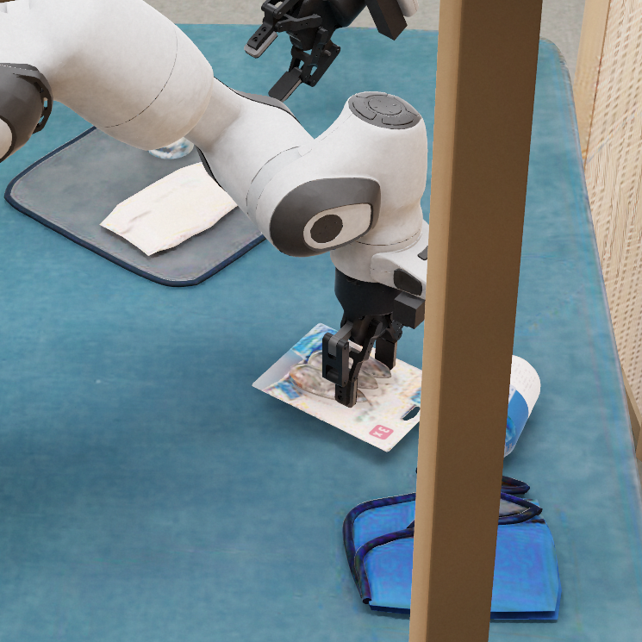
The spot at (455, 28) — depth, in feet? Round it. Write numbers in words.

Three feet.

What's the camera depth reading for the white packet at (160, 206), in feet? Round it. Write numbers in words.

Eight feet.

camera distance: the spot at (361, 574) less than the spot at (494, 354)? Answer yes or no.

No.

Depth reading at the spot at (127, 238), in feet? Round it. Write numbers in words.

Eight feet.

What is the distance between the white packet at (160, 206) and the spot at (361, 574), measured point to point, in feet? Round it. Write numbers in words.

Two feet.

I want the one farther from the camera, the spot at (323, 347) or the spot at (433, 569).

The spot at (323, 347).

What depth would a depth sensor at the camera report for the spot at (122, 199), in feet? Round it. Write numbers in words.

Eight feet.

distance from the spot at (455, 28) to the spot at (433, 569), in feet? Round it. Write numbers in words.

One foot.

